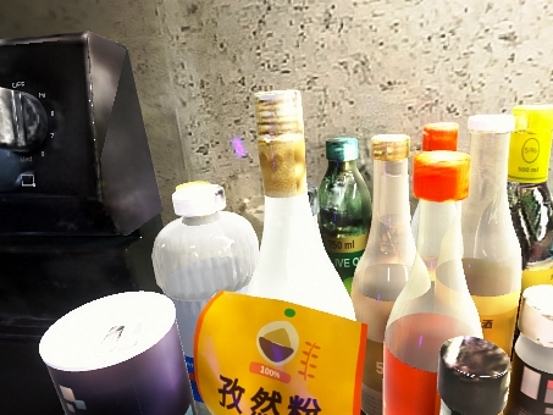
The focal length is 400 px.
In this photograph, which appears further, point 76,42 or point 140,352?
point 76,42

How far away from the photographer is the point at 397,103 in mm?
419

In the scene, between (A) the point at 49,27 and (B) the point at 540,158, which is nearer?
(B) the point at 540,158

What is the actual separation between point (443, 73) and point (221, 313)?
32.0cm

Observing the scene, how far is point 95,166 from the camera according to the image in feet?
1.209

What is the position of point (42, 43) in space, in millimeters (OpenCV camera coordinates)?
(-197, -139, 374)

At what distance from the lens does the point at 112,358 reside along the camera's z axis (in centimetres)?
25.4

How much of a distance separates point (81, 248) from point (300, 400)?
0.920 ft

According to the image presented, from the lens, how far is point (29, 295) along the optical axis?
45.1 cm

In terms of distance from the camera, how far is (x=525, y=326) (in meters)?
0.268

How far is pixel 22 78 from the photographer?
15.02 inches

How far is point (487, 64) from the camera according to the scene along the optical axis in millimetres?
385

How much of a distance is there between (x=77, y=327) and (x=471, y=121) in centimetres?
30.4

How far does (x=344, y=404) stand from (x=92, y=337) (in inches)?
6.85

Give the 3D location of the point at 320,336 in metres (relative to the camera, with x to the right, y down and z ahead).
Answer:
(0.028, 0.080, 0.241)

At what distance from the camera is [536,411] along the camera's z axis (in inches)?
10.74

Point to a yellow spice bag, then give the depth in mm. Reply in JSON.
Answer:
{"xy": [302, 382], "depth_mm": 250}

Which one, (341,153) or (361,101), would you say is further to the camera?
(361,101)
